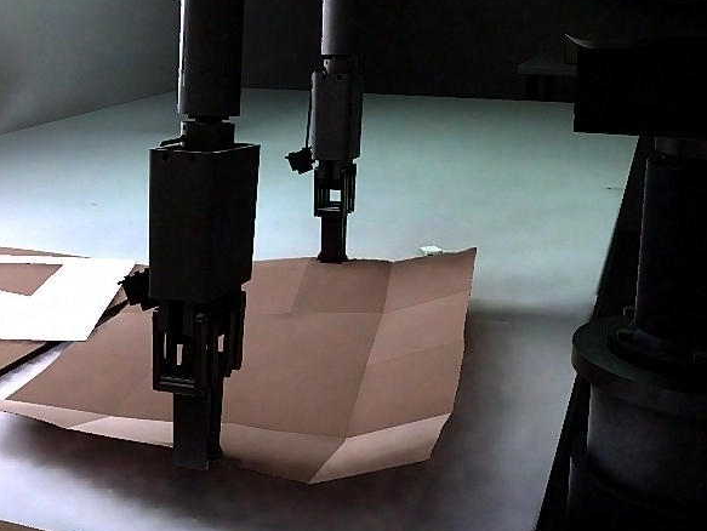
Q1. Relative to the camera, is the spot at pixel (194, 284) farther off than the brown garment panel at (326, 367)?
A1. Nope.

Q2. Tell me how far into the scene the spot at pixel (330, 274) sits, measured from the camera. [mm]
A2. 1197 mm.

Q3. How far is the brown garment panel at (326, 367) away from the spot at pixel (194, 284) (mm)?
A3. 336 mm.

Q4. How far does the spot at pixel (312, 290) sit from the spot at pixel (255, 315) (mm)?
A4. 74 mm.

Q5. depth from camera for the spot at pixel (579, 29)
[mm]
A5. 497 mm.

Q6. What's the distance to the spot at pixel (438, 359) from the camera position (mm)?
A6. 938 mm.

